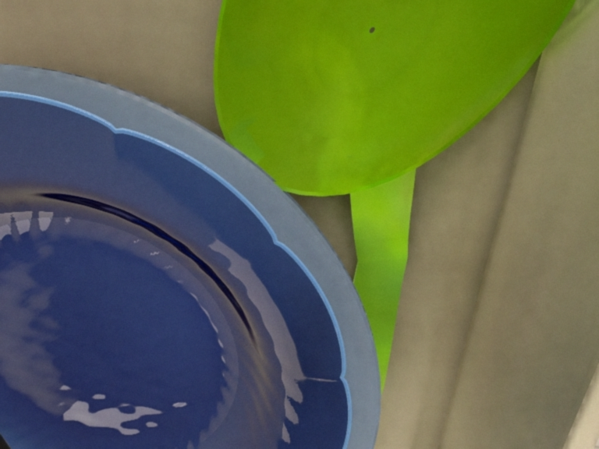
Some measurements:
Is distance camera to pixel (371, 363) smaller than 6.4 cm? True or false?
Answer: False
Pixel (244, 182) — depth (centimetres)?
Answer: 13.4
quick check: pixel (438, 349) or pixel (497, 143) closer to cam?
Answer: pixel (497, 143)
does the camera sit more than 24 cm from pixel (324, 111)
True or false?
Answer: False
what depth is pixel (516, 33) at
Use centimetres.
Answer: 11.4
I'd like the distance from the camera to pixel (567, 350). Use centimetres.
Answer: 12.0
